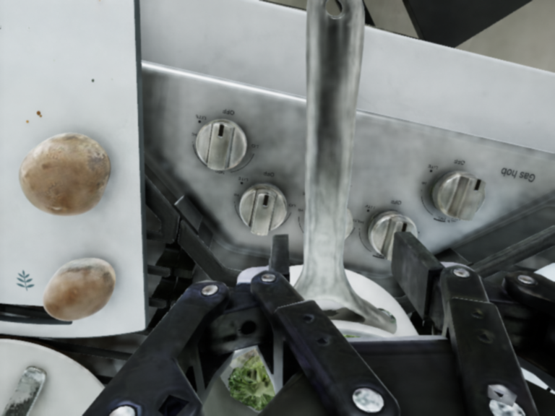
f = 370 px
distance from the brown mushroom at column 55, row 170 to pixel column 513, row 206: 40 centimetres
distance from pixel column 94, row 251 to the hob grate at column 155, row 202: 7 centimetres
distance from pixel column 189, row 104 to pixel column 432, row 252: 27 centimetres
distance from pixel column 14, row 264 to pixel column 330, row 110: 31 centimetres
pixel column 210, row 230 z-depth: 38 centimetres
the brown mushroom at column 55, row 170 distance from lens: 25 centimetres
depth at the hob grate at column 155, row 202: 31 centimetres
